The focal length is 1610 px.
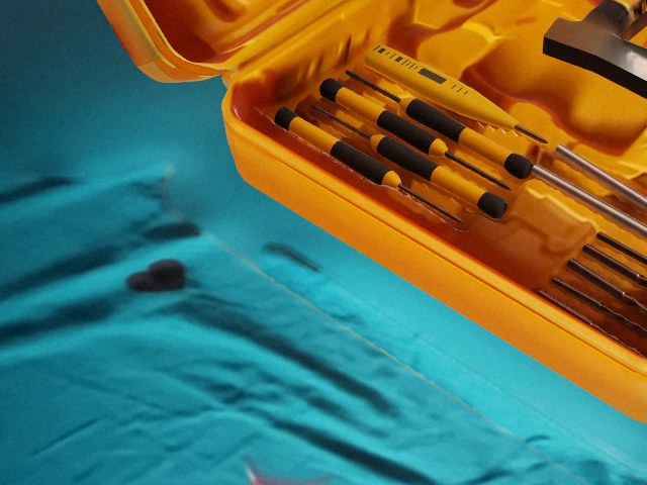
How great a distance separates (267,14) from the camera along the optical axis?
858 mm

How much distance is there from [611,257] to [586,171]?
0.061m

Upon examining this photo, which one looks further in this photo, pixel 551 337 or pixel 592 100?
pixel 592 100

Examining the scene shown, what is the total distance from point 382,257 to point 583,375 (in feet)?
0.383

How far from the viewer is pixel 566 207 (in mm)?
779

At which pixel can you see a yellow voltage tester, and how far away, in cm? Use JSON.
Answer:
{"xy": [384, 59], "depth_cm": 86.2}

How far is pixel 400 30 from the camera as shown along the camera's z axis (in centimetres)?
87.8

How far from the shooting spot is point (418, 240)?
0.729 m

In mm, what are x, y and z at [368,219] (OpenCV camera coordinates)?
(21, -11, 748)

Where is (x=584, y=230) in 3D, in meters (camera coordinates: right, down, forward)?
(0.125, -0.006, 0.769)

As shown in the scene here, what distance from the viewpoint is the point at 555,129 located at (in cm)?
82.0

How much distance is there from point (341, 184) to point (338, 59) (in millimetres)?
126

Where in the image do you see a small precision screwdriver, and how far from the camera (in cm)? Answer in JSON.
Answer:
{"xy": [405, 158], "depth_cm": 80.8}

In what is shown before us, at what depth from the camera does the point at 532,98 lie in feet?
2.762

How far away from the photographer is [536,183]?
2.587 ft

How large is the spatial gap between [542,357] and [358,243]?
10.9cm

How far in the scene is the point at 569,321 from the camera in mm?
685

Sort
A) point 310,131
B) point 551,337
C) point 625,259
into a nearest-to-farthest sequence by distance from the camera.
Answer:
point 551,337
point 625,259
point 310,131

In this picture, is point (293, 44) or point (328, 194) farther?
point (293, 44)
